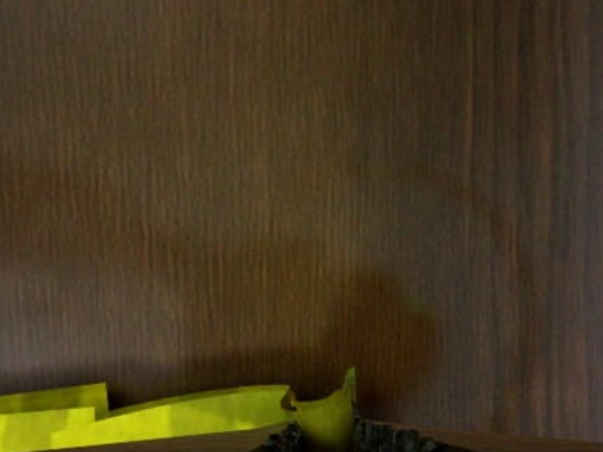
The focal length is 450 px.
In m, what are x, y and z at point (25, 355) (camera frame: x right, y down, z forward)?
(-0.068, 0.032, 0.113)

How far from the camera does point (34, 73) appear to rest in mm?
113

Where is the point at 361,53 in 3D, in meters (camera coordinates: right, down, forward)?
(0.016, -0.045, 0.117)

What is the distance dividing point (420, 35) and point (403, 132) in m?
0.026

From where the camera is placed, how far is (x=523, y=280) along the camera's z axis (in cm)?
11.8

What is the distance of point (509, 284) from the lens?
0.118 meters

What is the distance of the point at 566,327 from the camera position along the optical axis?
0.388 ft

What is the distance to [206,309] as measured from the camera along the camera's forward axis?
0.115 metres

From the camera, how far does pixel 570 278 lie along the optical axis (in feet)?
0.388

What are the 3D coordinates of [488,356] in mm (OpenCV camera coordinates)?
(48, 34, 117)

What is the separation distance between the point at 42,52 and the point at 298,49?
0.210 ft

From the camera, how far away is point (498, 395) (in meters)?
0.117

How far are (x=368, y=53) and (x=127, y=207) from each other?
7.3 centimetres

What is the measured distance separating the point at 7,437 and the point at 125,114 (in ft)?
0.258

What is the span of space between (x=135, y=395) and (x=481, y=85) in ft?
0.388

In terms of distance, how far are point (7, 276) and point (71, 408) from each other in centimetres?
3.6

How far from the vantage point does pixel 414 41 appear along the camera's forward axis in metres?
0.117

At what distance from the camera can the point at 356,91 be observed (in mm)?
117
